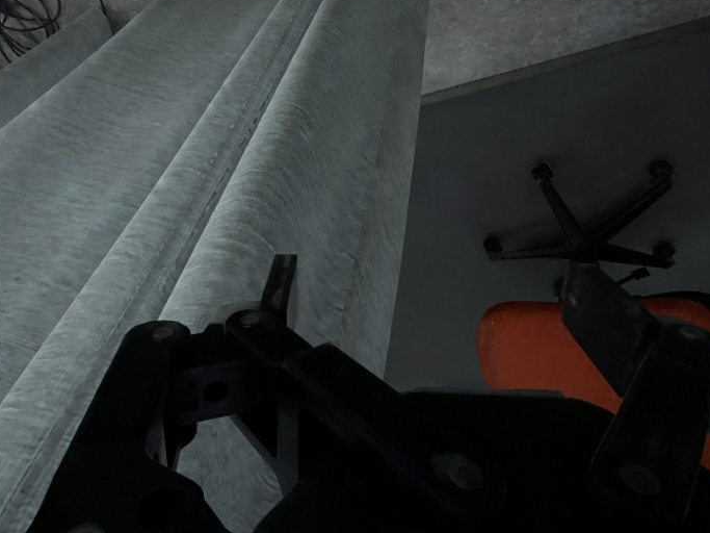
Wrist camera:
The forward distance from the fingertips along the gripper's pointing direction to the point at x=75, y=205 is 30.7cm.
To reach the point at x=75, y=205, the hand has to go left.
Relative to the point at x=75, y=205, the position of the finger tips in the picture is lower.
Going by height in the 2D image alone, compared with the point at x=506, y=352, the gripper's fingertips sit higher.
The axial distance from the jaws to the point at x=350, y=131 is 35.3cm.
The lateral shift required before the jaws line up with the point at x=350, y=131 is 1.6cm left.
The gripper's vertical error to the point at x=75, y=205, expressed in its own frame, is 8.4cm down.
